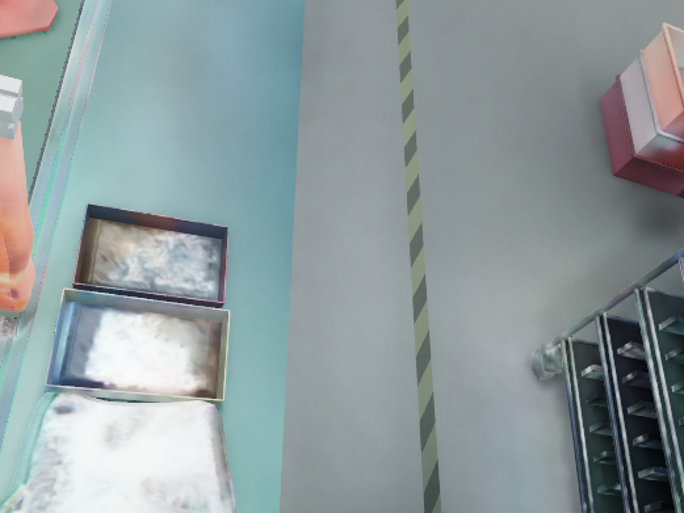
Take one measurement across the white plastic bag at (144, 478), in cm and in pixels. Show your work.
Real size ≈ 27.1 cm
Edge pixels: (14, 474), (232, 482)
Size in pixels = √((232 − 14)² + (482 − 474)²) = 218 px
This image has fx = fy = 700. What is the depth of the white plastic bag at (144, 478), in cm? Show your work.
Distance = focal length × real size / size in pixels = 700 × 27.1 / 218 = 87.0 cm
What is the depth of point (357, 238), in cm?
218.2
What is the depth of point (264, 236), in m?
1.212
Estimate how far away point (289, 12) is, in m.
1.494
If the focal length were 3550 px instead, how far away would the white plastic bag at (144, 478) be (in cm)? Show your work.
Distance = focal length × real size / size in pixels = 3550 × 27.1 / 218 = 441.3 cm
